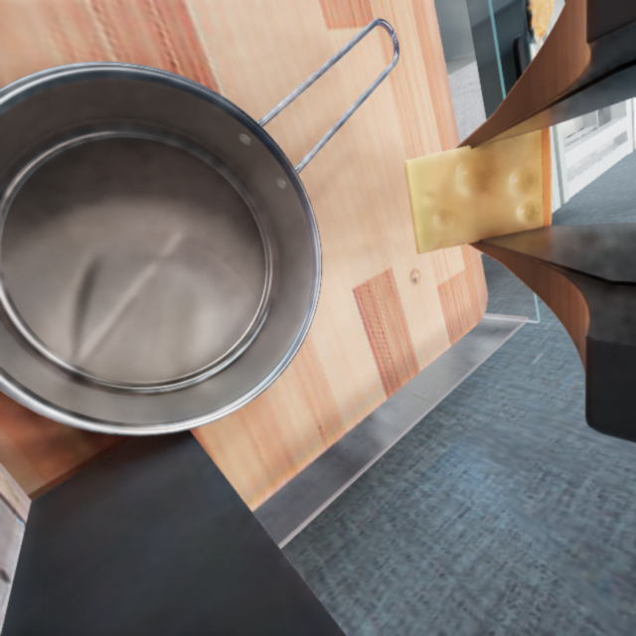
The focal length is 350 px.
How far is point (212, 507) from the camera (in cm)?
7.6
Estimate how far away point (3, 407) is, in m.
0.102
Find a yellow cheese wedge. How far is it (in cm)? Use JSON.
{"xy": [478, 181], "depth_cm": 14.1}
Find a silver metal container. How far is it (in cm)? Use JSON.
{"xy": [114, 305], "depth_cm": 11.4}
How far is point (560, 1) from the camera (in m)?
0.349
